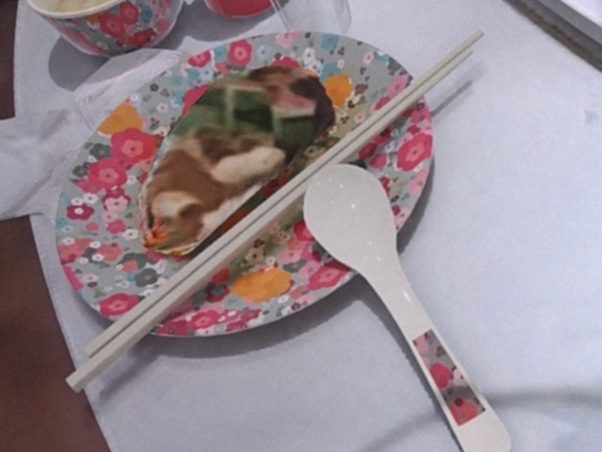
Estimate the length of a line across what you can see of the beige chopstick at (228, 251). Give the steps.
True size: about 26.6 cm
Edge pixels: (70, 387), (469, 47)
Apparent size = sqrt((469 - 70)^2 + (387 - 47)^2) = 524 px
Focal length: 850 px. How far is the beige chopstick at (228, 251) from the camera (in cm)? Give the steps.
Distance from the camera = focal length * true size / apparent size = 850 * 26.6 / 524 = 43.1 cm
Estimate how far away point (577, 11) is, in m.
0.456
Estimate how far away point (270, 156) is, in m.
0.453
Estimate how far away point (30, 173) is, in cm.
53.0
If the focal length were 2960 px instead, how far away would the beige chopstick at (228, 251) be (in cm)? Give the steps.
Distance from the camera = focal length * true size / apparent size = 2960 * 26.6 / 524 = 150.3 cm
